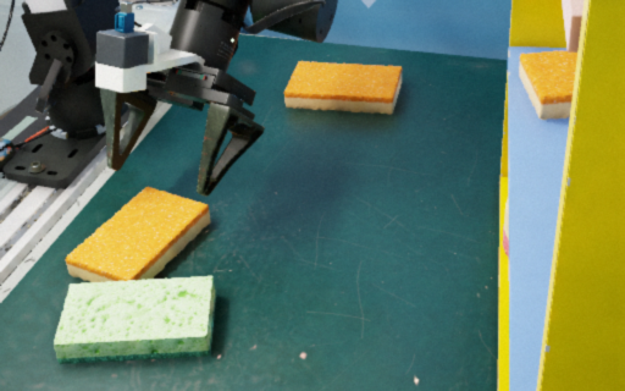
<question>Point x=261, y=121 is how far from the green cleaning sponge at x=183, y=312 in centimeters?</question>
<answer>31.1</answer>
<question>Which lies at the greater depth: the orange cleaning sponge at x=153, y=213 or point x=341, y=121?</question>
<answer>point x=341, y=121</answer>
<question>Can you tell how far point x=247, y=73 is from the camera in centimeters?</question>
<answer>110.0</answer>
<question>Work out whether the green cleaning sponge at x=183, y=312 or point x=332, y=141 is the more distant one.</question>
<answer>point x=332, y=141</answer>
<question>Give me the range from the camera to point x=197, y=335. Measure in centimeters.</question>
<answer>73.3</answer>
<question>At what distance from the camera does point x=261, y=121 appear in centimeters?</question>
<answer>101.5</answer>
